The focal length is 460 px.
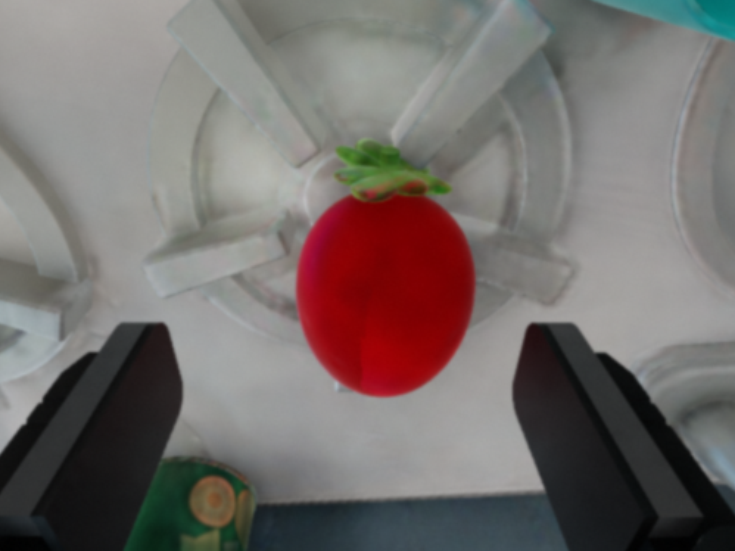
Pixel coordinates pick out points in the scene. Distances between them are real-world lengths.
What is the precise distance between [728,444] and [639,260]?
8.0cm

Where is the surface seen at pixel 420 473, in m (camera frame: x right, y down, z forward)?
(0.026, 0.097, 0.231)

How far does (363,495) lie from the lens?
0.789 ft

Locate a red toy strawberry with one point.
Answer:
(357, 313)

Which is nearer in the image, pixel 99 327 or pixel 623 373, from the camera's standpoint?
pixel 623 373

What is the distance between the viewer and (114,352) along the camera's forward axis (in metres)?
0.073

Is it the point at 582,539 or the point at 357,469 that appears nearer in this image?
the point at 582,539

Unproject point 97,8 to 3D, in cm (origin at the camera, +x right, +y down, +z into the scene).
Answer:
(-7.3, -7.2, 12.1)

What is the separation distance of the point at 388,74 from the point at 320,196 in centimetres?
4.1

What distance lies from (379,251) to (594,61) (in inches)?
3.43

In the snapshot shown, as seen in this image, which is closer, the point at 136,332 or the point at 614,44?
the point at 136,332

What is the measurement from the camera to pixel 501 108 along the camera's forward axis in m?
0.136

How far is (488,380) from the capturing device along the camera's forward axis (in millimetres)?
197

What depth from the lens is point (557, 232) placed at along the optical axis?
0.159 meters

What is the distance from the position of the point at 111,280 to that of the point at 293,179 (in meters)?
0.082

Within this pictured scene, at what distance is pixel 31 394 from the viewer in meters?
0.199

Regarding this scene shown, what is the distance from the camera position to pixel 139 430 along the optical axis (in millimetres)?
73

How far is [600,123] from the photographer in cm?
14.0
